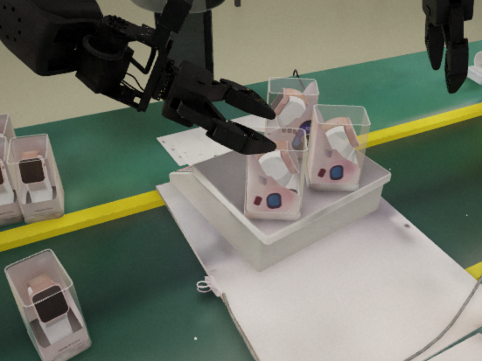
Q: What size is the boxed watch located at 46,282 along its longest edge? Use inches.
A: Around 6.2 inches
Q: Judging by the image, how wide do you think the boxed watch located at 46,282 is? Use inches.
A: Around 3.1 inches
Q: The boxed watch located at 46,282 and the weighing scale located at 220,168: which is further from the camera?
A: The weighing scale
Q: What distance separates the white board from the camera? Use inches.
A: Around 32.6 inches
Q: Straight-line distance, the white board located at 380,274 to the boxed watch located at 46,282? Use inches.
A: Around 20.0 inches
